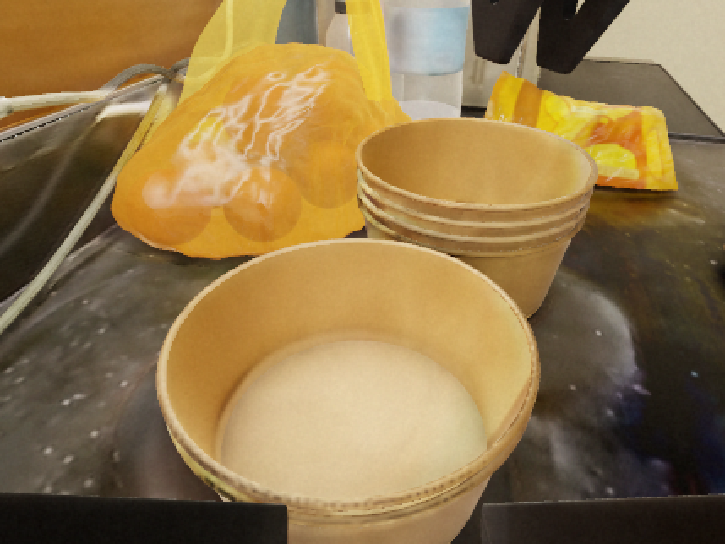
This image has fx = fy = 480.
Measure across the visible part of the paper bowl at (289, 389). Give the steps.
Actual span ≈ 13.6 cm
Edge pixels: (157, 376), (539, 376)
Span in the image = 539 - 157 = 382 px
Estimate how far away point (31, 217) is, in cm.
32.5
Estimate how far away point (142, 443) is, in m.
0.228
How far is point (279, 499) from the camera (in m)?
0.132
